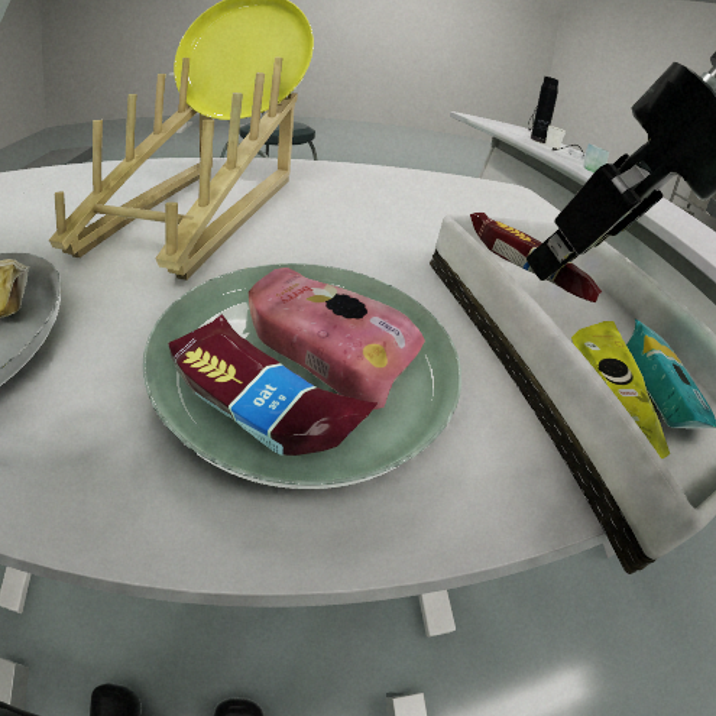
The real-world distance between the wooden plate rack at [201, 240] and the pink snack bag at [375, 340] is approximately 7 in.
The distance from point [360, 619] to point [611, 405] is 30 in.
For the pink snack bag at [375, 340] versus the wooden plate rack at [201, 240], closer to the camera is the pink snack bag.
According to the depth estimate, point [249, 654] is 25 in from the camera.
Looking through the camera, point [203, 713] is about 20 in away.
